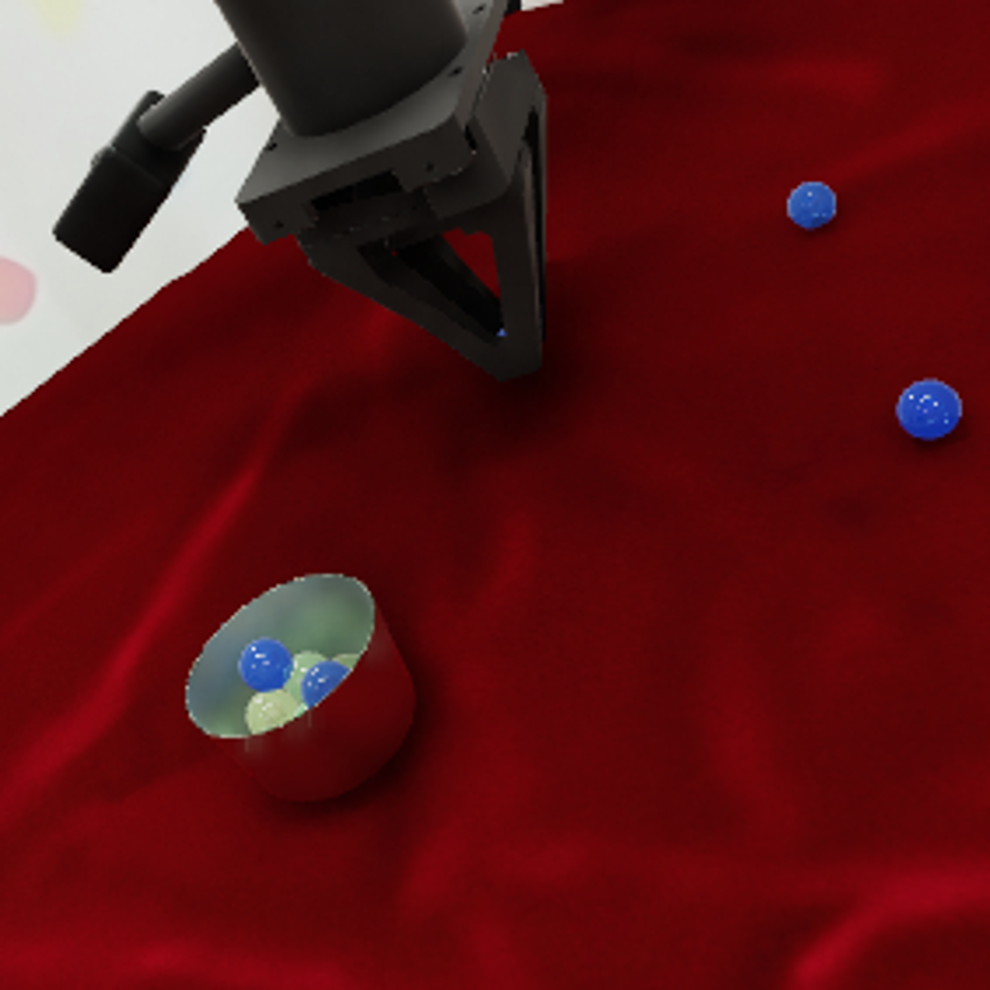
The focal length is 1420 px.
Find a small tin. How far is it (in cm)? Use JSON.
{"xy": [344, 746], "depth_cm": 32.8}
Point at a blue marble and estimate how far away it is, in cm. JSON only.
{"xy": [925, 404], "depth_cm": 32.4}
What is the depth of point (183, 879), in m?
0.346
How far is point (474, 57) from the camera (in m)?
0.370
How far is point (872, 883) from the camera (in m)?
0.253
